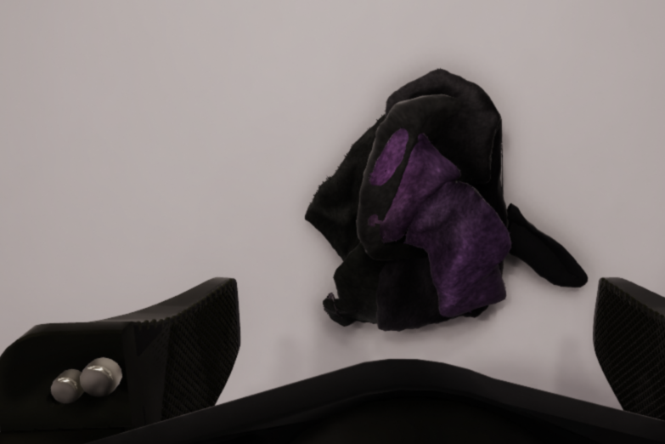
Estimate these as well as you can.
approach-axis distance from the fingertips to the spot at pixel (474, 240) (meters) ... 0.03
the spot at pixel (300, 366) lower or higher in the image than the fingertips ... lower
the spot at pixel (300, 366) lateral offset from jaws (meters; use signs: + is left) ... 0.04
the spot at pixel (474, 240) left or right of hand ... right
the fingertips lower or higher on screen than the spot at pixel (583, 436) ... higher
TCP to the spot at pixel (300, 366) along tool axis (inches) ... 3
